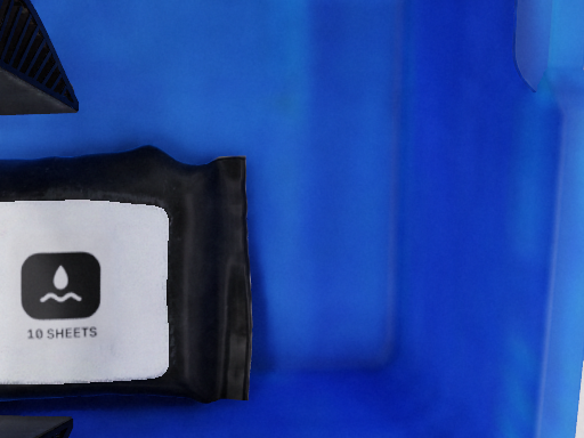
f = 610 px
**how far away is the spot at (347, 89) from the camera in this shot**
21.0 centimetres

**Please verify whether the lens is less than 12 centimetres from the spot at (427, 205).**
No

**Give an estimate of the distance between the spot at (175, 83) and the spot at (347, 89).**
5.9 centimetres

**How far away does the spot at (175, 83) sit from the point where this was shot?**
20.4 centimetres

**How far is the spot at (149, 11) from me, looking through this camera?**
20.1 centimetres

